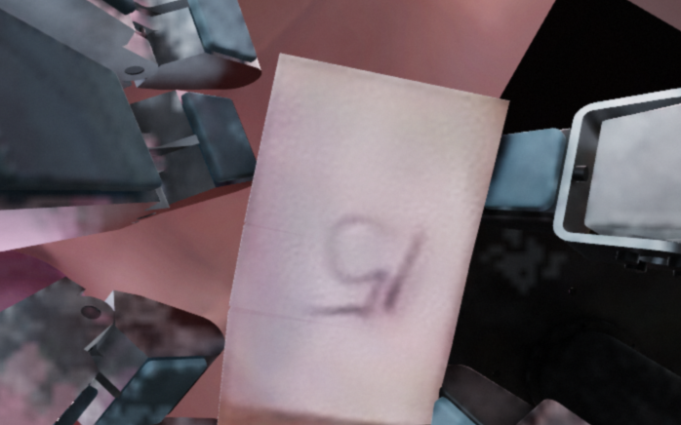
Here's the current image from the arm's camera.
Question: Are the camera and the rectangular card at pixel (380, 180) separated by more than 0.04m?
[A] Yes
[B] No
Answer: A

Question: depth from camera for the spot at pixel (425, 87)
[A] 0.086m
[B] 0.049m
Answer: A

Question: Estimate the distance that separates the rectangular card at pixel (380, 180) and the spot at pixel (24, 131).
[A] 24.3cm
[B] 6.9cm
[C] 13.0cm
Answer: B

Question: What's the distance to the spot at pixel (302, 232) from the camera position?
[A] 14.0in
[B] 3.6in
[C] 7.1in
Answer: B

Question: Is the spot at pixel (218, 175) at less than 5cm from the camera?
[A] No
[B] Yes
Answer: A

